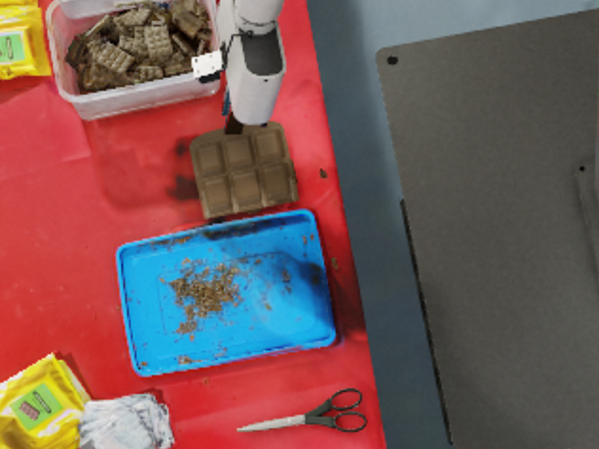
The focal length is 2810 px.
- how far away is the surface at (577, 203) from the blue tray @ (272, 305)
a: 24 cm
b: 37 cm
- b
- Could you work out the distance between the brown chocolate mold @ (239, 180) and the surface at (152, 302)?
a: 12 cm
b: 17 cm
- b
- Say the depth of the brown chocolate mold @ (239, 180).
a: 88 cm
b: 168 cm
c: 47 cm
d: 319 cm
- d
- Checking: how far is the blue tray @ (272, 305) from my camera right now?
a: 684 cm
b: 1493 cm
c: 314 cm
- c
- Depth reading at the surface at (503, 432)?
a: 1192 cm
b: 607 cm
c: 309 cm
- c
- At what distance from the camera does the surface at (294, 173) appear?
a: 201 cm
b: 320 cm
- b
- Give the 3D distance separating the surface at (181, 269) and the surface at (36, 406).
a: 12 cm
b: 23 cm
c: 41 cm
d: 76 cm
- b
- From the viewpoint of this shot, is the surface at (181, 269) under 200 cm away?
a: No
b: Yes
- a
